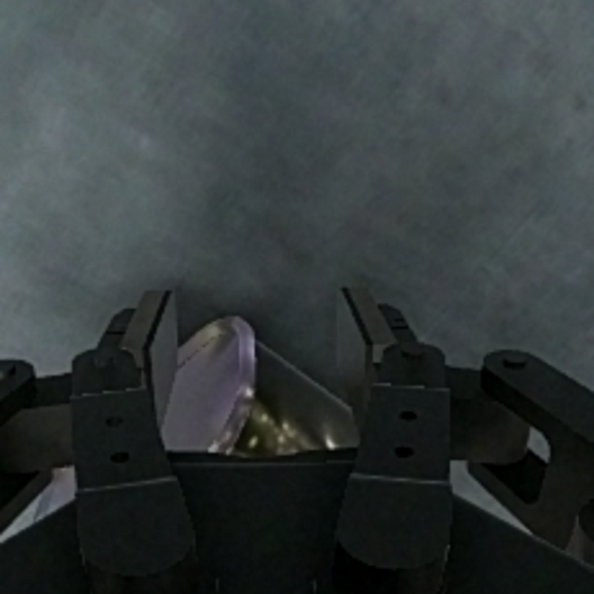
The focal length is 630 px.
What's the camera depth reading for the surface at (x=255, y=461) (centimeters)? Leave out the unit. Answer: 8.9
From this vantage point, how far off is the surface at (x=567, y=402) (centimeters)? Leave out the unit. Answer: 9.9
please estimate depth for the surface at (x=374, y=345)
Report lengths in centimeters. Leave out the unit. Answer: 12.4
How distant is the surface at (x=81, y=464) from the surface at (x=268, y=543) (centimeters)? Leave out the unit. Answer: 2.6
From where this photo was taken, how far away is the surface at (x=81, y=464) (centimeters)? Leave out the unit. Answer: 7.5
Which is further off, the surface at (x=273, y=528) or the surface at (x=284, y=399)? Answer: surface at (x=284, y=399)
